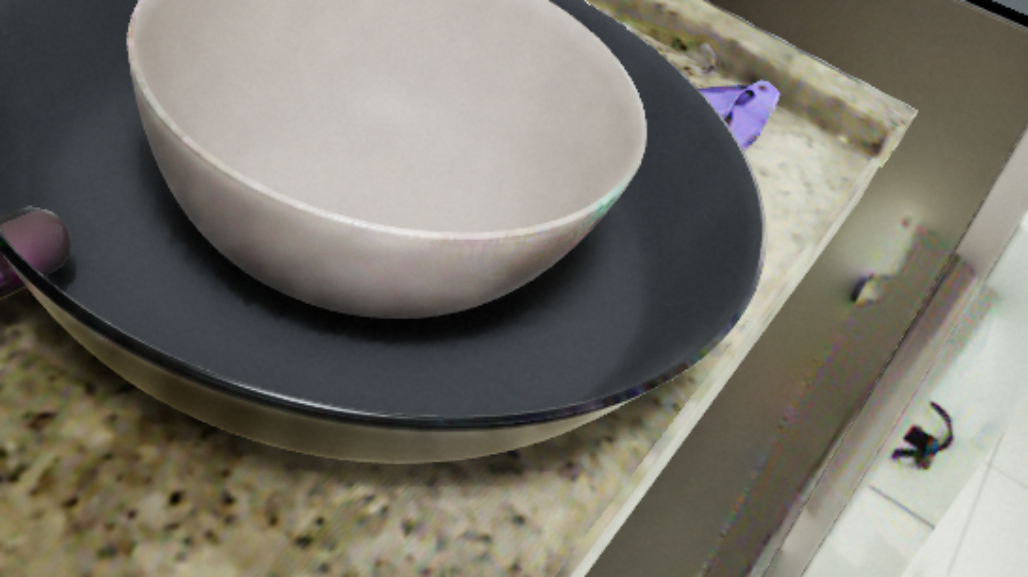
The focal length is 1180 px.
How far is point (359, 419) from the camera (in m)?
0.26
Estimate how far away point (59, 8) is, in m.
0.37
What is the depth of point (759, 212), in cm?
35.7
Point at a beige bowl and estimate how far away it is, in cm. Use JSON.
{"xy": [451, 144], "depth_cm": 40.1}
